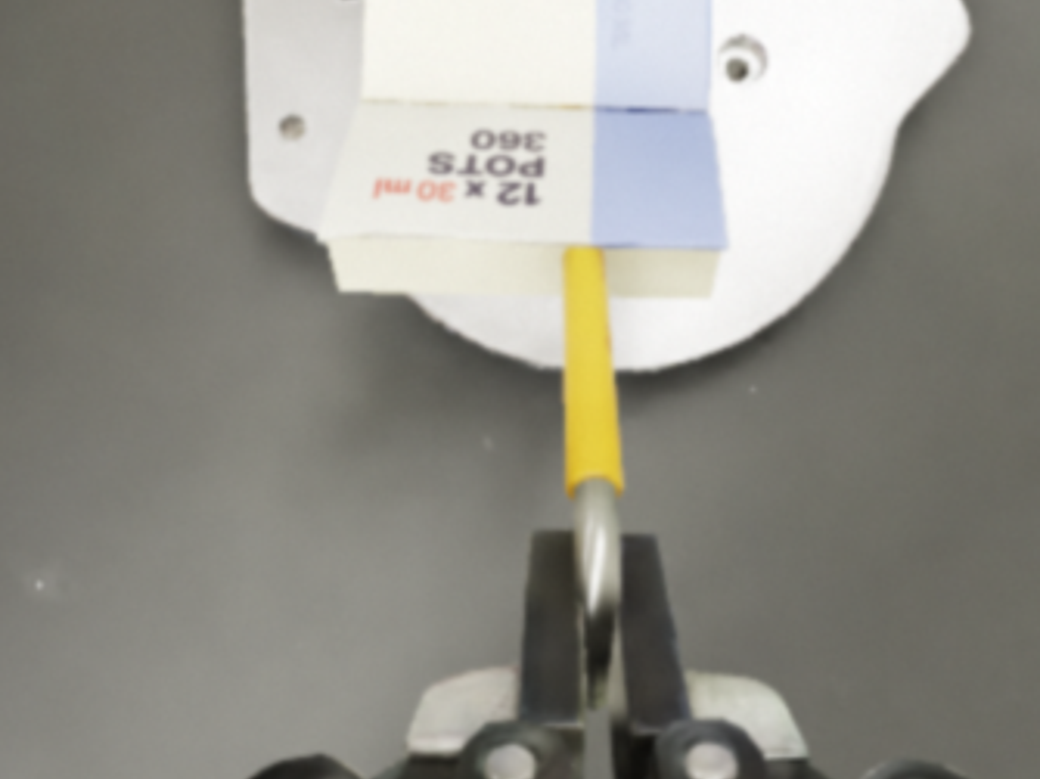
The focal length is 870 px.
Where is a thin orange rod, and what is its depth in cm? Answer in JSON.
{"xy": [585, 380], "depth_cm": 12.7}
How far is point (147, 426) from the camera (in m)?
0.239
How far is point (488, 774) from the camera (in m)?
0.081
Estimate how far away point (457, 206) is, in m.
0.154
